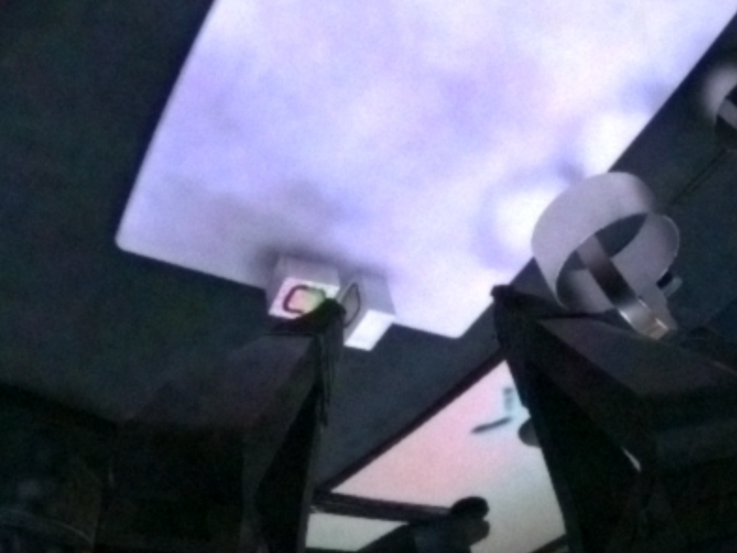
To point the jaws dead-on at the point at column 436, row 323, how much should they move horizontally and vertically in the gripper frame? Reply in plain English.
The end effector points straight at the point at column 436, row 323 after shifting 27 millimeters to the right and 198 millimeters down.

Would moving the gripper 200 millimeters in its pointing direction leave it still before the large biscuit cutter seen at column 621, row 194? (yes/no)
No

what's the forward distance to the point at column 436, row 323 from the fingertips along the gripper's pointing direction
Reply in plain English.
In the gripper's forward direction, the gap from the tips to the point at column 436, row 323 measures 241 millimeters.

How far away from the fingertips is the point at column 372, row 175? Reply in plain English.
Right now, the point at column 372, row 175 is 209 millimeters from the gripper tips.

How should I move, left or right, to get my gripper in line with the large biscuit cutter seen at column 621, row 194? Reply in plain English.
Relative to the end effector, the large biscuit cutter seen at column 621, row 194 falls on the right.

